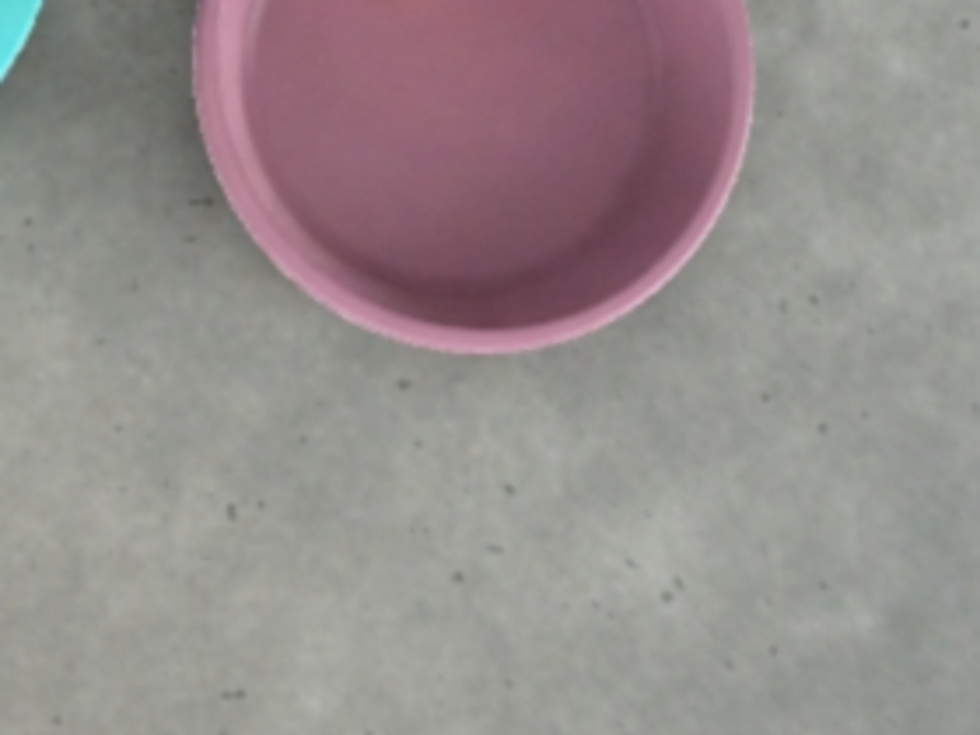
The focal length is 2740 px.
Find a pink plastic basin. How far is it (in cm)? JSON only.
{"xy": [600, 36], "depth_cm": 186.7}
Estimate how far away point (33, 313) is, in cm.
178.4
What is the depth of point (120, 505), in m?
1.776
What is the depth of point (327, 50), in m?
1.835
